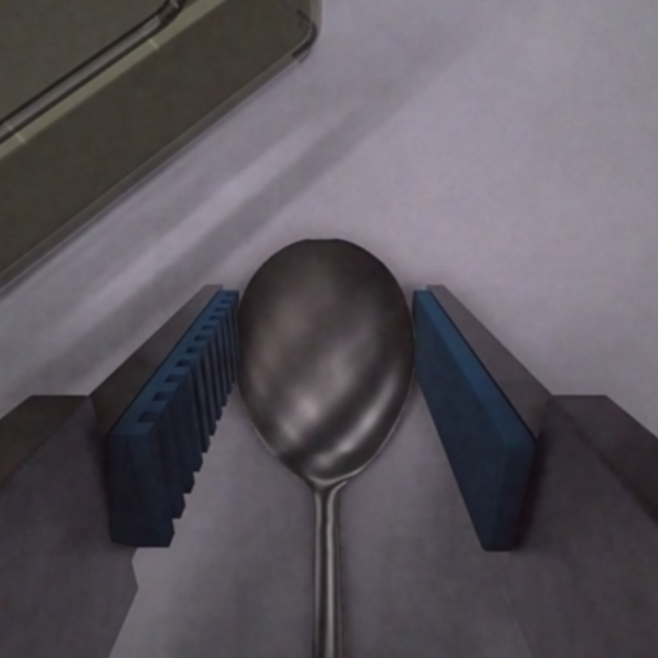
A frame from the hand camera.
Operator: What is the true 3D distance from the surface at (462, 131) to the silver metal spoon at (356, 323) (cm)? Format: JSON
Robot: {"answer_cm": 6.2}
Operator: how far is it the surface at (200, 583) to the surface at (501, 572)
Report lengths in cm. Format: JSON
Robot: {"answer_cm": 6.1}
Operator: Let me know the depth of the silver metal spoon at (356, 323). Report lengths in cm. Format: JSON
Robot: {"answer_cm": 8.8}
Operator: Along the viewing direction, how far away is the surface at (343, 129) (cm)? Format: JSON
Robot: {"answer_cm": 10.7}
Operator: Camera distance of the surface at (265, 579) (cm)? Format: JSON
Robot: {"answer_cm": 8.6}
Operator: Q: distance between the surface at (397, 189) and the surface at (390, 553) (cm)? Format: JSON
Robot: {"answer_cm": 8.4}
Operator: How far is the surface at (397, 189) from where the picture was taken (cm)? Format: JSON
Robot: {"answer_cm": 10.4}
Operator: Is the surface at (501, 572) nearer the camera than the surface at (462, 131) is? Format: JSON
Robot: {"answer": true}
